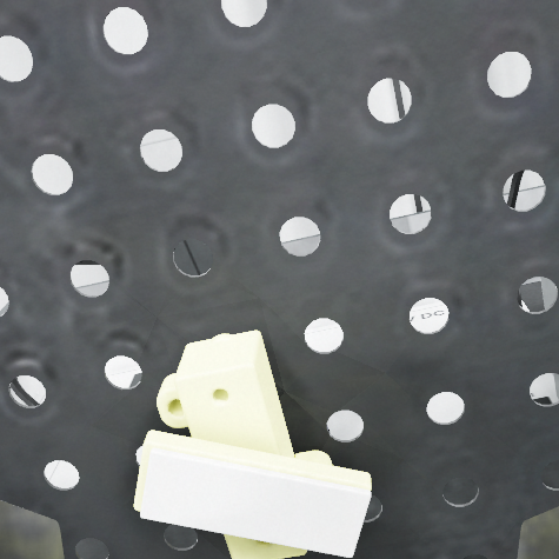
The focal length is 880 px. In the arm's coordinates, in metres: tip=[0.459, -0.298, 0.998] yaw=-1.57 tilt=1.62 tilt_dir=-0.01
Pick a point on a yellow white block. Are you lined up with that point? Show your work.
Yellow white block: at (300, 497)
Going straight down, the gripper lands: below the picture
Error right in the picture ≈ 0.000 m
Error up in the picture ≈ 0.016 m
Picture right, in the arm's axes = (cos(yaw), sin(yaw)) = (cos(-1.57), sin(-1.57)) = (0.001, -1.000)
Picture up, in the arm's axes = (-sin(yaw), cos(yaw)) = (1.000, 0.001)
Move = error right × picture right + error up × picture up = 0.000 × (0.001, -1.000) + 0.016 × (1.000, 0.001) = (0.016, 0.000) m
Target = tip + move = (0.459, -0.298) + (0.016, 0.000) = (0.475, -0.298) m
Distance to move = √(0.016² + 0.000²) = 0.016 m
Lined up (within 0.02 m)? 0.016 < 0.02, so yes
